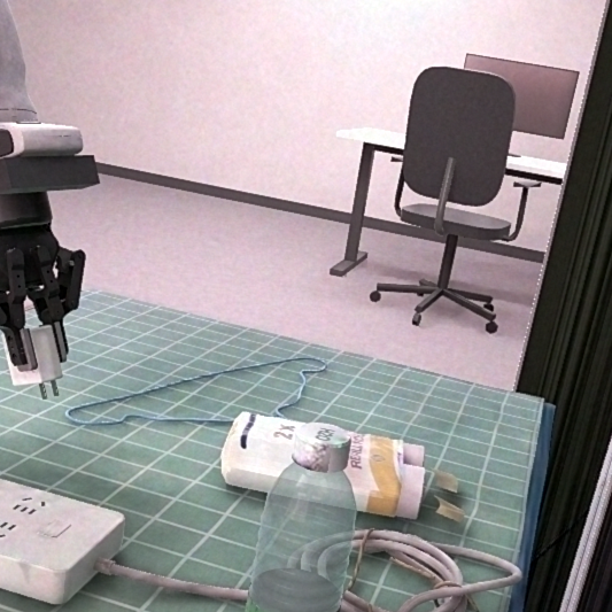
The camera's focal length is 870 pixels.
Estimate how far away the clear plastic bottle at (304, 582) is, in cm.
52.4
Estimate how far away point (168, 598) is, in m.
0.610
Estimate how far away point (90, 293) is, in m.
1.280
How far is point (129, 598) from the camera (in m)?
0.602
